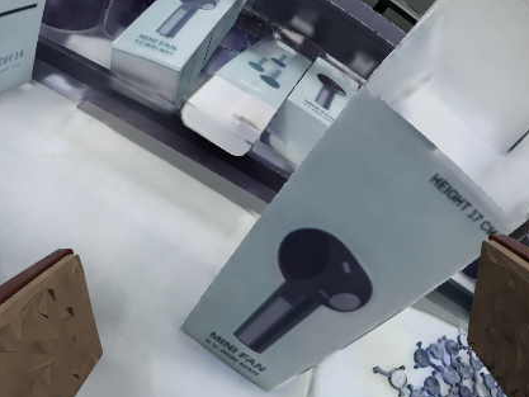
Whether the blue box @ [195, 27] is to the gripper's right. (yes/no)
No
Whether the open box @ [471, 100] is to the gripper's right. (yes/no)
Yes
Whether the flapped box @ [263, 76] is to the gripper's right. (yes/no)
No
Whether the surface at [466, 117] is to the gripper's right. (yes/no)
Yes
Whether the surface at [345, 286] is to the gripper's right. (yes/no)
Yes
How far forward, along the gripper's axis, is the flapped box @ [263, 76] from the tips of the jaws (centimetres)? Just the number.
34.4
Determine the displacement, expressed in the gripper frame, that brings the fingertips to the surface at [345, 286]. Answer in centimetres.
2.5 right, 3.3 down, 8.0 forward
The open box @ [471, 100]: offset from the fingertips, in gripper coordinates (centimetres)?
8.2 right, 4.5 up, 9.7 forward
